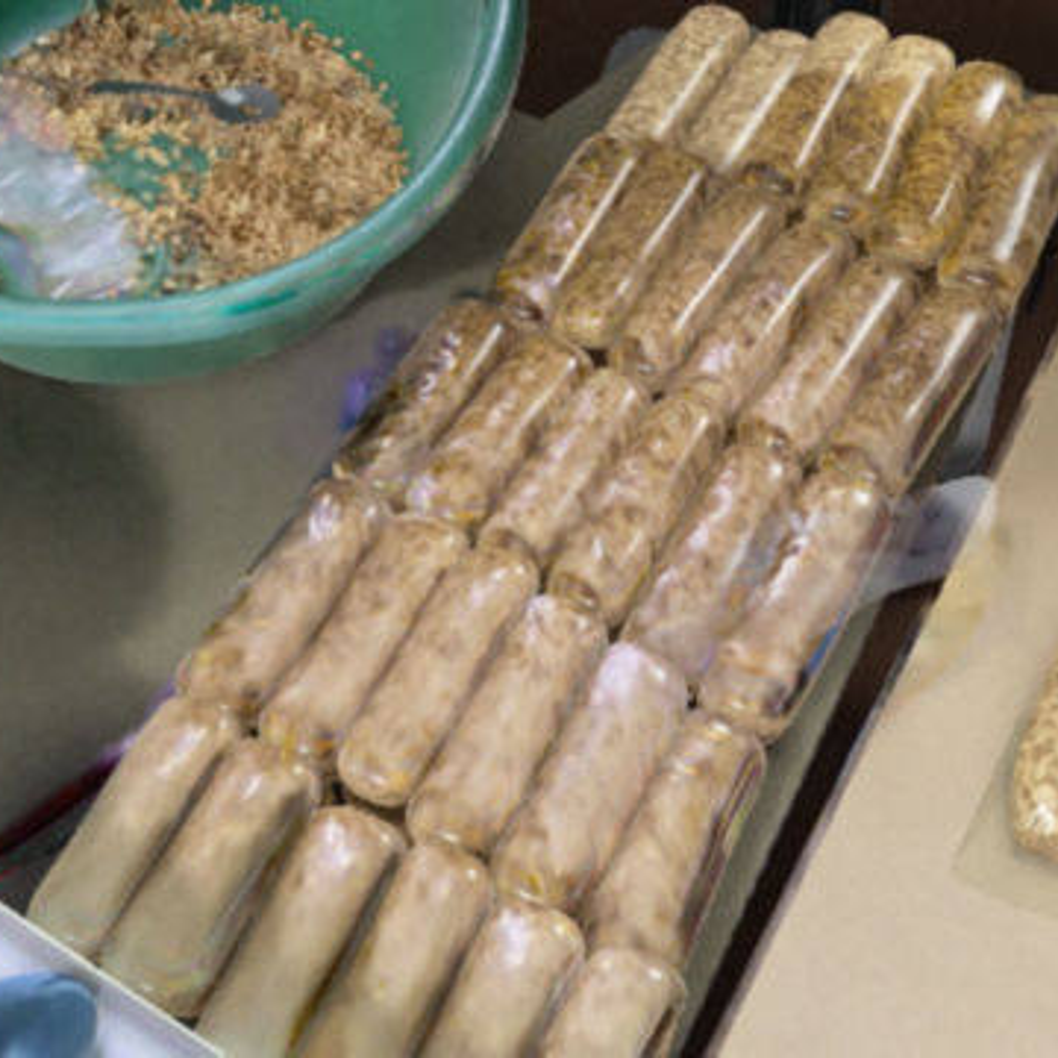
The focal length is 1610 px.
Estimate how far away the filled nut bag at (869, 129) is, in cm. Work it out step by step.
Physical size ≈ 4.5 cm
Opposite edges: (846, 117), (911, 151)
Apparent size = √((911 − 846)² + (151 − 117)²) = 73 px
Depth = focal length × physical size ÷ apparent size = 1610 × 4.5 ÷ 73 = 99.2 cm
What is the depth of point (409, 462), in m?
0.900
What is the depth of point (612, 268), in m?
0.934
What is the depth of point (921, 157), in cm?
96.1
